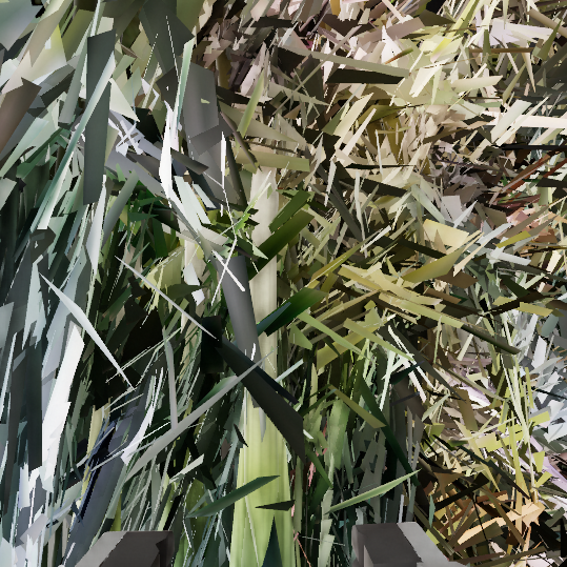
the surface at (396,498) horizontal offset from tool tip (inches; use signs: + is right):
3.8
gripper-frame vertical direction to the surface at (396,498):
down
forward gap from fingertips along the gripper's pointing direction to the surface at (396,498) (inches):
7.0
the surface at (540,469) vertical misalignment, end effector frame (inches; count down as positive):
1.5
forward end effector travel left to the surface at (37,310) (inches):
5.8
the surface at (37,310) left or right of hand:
left
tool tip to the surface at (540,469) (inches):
9.6
